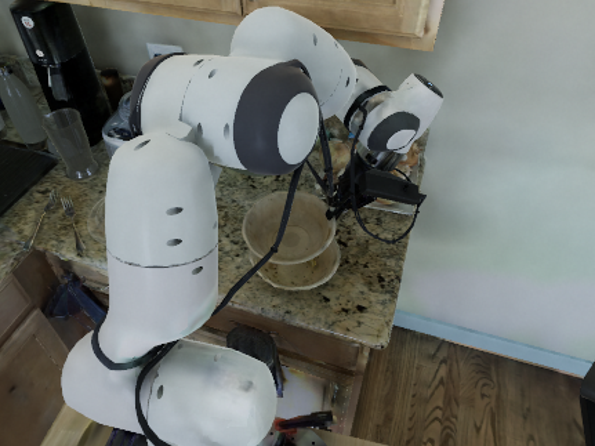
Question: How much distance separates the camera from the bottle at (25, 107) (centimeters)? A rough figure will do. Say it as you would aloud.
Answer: One hundred thirty centimetres

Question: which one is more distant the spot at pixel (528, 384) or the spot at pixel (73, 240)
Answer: The spot at pixel (528, 384)

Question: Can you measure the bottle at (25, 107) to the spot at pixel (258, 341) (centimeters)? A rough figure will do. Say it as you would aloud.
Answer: Ninety-five centimetres

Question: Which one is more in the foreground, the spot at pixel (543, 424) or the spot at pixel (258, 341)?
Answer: The spot at pixel (258, 341)

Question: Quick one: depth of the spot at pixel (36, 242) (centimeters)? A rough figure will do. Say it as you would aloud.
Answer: One hundred sixteen centimetres

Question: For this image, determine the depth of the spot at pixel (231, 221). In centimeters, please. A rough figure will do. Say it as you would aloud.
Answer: One hundred twenty-one centimetres

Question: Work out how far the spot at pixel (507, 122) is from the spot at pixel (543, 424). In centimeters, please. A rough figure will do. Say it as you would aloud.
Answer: One hundred nineteen centimetres

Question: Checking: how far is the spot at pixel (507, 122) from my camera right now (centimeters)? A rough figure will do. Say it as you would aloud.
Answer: One hundred twenty-five centimetres

